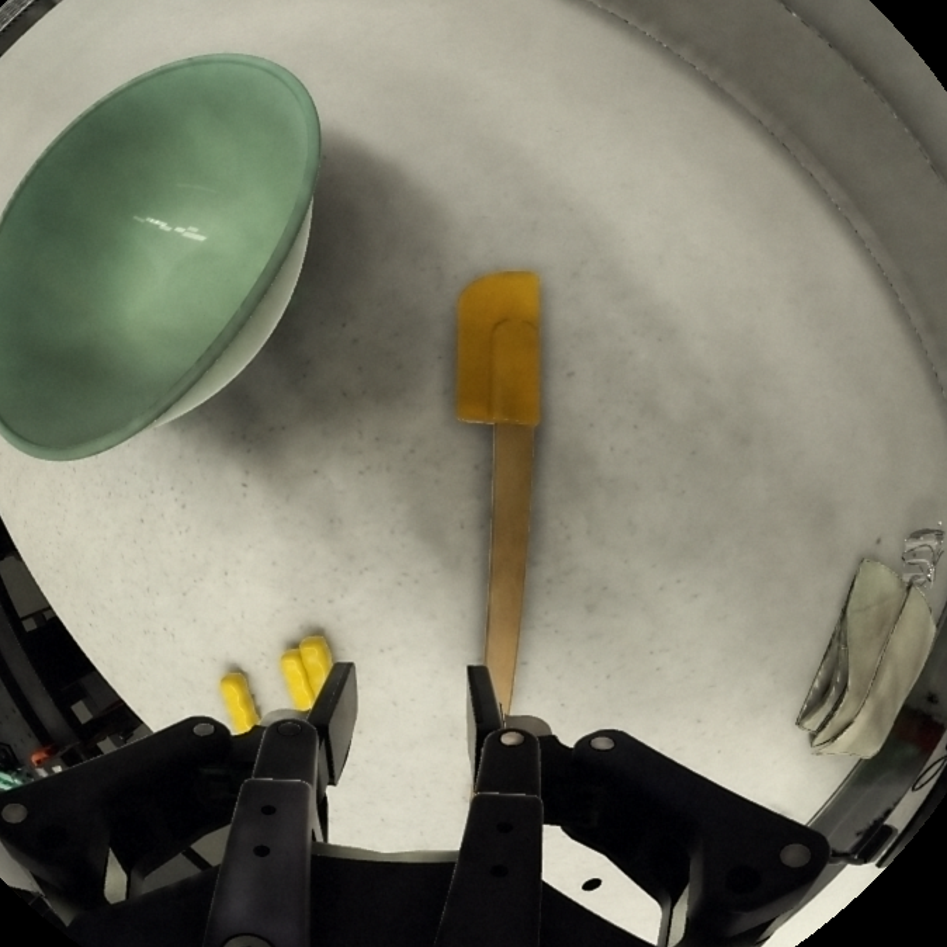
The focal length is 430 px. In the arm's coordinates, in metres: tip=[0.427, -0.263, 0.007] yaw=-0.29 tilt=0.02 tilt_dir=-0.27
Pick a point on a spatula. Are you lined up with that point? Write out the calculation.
Spatula: at (486, 353)
Going straight down, the gripper lands at: (417, 628)
Gap right in the picture ≈ 0.029 m
Gap up in the picture ≈ 0.122 m
Picture right, in the arm's axes = (cos(yaw), sin(yaw)) = (cos(-0.29), sin(-0.29)) = (0.958, -0.286)
Picture up, in the arm's axes = (-sin(yaw), cos(yaw)) = (0.286, 0.958)
Move = gap right × picture right + gap up × picture up = 0.029 × (0.958, -0.286) + 0.122 × (0.286, 0.958) = (0.063, 0.109) m
Target = tip + move = (0.427, -0.263) + (0.063, 0.109) = (0.490, -0.154) m
Distance to move = √(0.063² + 0.109²) = 0.126 m
Lined up (within 0.02 m)? 0.126 ≥ 0.02, so no
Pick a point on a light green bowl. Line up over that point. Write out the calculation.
Light green bowl: at (136, 197)
Going straight down, the gripper lands at: (417, 628)
Gap right in the picture ≈ -0.145 m
Gap up in the picture ≈ 0.206 m
Picture right, in the arm's axes = (cos(yaw), sin(yaw)) = (cos(-0.29), sin(-0.29)) = (0.958, -0.286)
Picture up, in the arm's axes = (-sin(yaw), cos(yaw)) = (0.286, 0.958)
Move = gap right × picture right + gap up × picture up = -0.145 × (0.958, -0.286) + 0.206 × (0.286, 0.958) = (-0.080, 0.239) m
Target = tip + move = (0.427, -0.263) + (-0.080, 0.239) = (0.347, -0.024) m
Distance to move = √((-0.080)² + 0.239²) = 0.252 m
Lined up to begin with (within 0.02 m)? 0.252 ≥ 0.02, so no
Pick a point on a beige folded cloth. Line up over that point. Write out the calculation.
Beige folded cloth: at (888, 616)
Going straight down, the gripper lands at: (417, 628)
Gap right in the picture ≈ 0.347 m
Gap up in the picture ≈ -0.047 m (as if seen from straight overhead; perspective puts the point's pixel above the landing spot)
Picture right, in the arm's axes = (cos(yaw), sin(yaw)) = (cos(-0.29), sin(-0.29)) = (0.958, -0.286)
Picture up, in the arm's axes = (-sin(yaw), cos(yaw)) = (0.286, 0.958)
Move = gap right × picture right + gap up × picture up = 0.347 × (0.958, -0.286) + (-0.047) × (0.286, 0.958) = (0.319, -0.144) m
Target = tip + move = (0.427, -0.263) + (0.319, -0.144) = (0.746, -0.407) m
Distance to move = √(0.319² + (-0.144)²) = 0.350 m
Lined up to begin with (within 0.02 m)? 0.350 ≥ 0.02, so no
